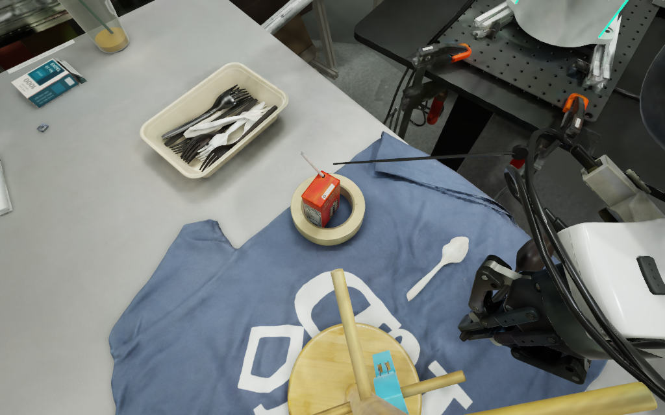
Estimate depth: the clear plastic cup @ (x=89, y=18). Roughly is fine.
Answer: Approximately 61 cm.
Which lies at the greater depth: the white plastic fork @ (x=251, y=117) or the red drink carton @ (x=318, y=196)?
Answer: The white plastic fork.
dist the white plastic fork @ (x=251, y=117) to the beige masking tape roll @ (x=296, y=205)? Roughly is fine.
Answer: Approximately 20 cm.
